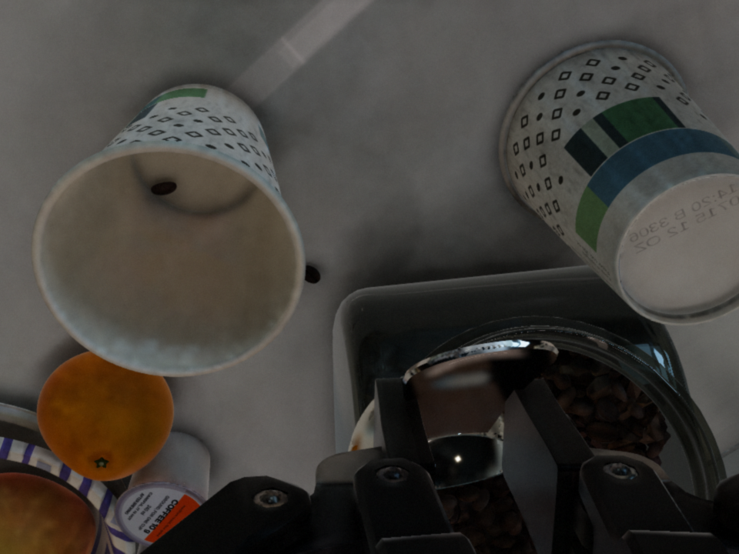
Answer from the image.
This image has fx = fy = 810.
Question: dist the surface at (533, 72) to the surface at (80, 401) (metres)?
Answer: It comes to 0.255 metres.

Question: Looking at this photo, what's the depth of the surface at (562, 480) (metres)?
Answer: About 0.132 metres.

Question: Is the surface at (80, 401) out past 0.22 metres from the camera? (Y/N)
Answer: Y.

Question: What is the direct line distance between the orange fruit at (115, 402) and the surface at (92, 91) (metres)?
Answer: The distance is about 0.141 metres.

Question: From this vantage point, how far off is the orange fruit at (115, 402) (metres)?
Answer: The orange fruit at (115, 402) sits about 0.373 metres away.

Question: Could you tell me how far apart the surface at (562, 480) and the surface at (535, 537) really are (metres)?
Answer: Estimated: 0.020 metres.

